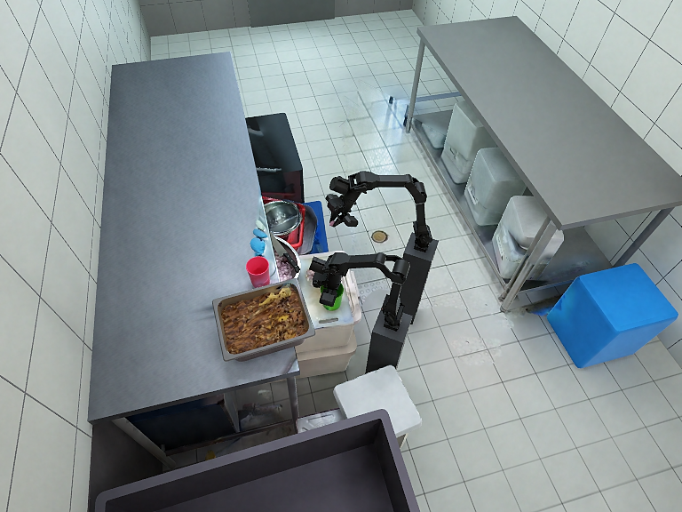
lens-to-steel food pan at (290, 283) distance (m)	1.71
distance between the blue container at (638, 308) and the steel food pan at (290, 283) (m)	1.76
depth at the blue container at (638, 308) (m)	2.26
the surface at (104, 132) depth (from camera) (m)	2.33
